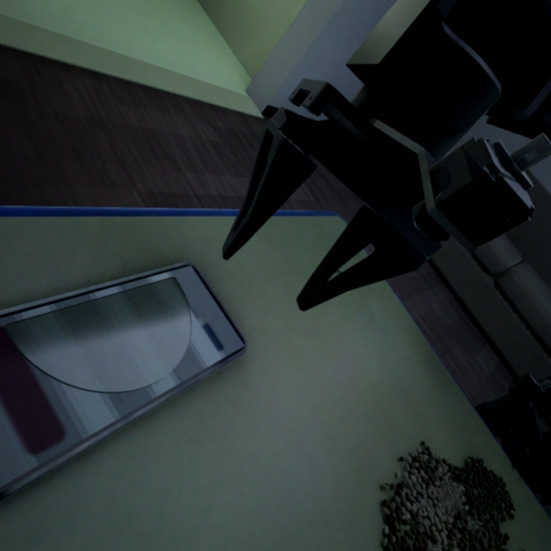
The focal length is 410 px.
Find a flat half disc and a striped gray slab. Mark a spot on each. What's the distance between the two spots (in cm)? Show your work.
Flat half disc: pixel (99, 334), depth ≈ 21.1 cm
Striped gray slab: pixel (62, 415), depth ≈ 18.1 cm
Gap across the image ≈ 3.2 cm
Depth gap = 21.1 − 18.1 = 3.0 cm
Straight-line distance = √(gap across the image² + depth gap²) = √(3.2² + 3.0²) = 4.4 cm
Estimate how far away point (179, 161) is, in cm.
178.0
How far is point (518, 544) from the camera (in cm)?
35.2
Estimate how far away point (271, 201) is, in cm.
20.2
